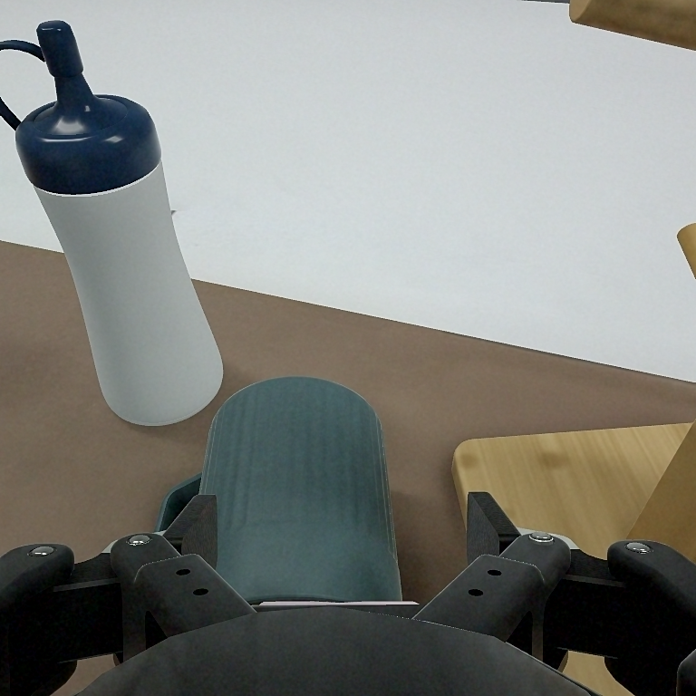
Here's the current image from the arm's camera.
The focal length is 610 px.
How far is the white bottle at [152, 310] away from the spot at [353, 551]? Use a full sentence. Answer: From the white bottle at [152, 310] to the spot at [353, 551] it is 15.7 centimetres.
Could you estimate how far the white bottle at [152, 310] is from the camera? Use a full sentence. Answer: From the lens, the white bottle at [152, 310] is about 29.6 centimetres away.
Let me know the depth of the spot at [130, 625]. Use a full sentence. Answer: The depth at the spot at [130, 625] is 11.8 centimetres.
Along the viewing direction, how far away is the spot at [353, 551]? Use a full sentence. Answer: Seen from the camera, the spot at [353, 551] lies at a depth of 20.7 centimetres.
